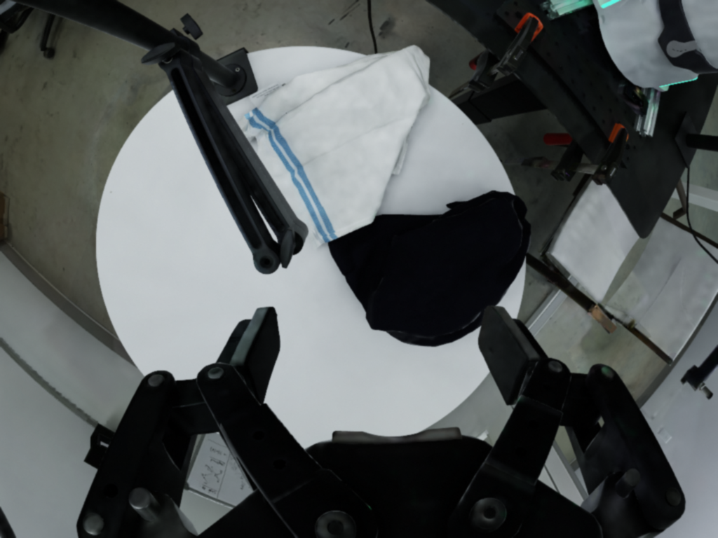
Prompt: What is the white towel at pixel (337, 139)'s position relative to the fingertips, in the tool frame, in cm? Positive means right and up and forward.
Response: (-4.0, 6.5, 36.0)

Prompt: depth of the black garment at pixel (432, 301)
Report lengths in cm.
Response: 48.8

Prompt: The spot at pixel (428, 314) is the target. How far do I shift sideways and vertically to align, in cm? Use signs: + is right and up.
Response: (10.1, -19.4)

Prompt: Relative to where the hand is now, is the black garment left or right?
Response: right

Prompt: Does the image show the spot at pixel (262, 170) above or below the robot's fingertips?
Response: Above

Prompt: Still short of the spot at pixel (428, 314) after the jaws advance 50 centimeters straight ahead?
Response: No

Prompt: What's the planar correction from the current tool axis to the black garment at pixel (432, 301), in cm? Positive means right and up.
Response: (10.4, -17.2)

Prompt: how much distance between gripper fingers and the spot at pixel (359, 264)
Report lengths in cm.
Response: 38.8

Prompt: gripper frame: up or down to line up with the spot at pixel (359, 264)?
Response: down

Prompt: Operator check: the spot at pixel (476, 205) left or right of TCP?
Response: right

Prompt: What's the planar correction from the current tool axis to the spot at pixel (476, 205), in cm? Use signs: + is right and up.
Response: (17.3, -2.9)

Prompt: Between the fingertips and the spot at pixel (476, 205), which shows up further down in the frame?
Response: The fingertips

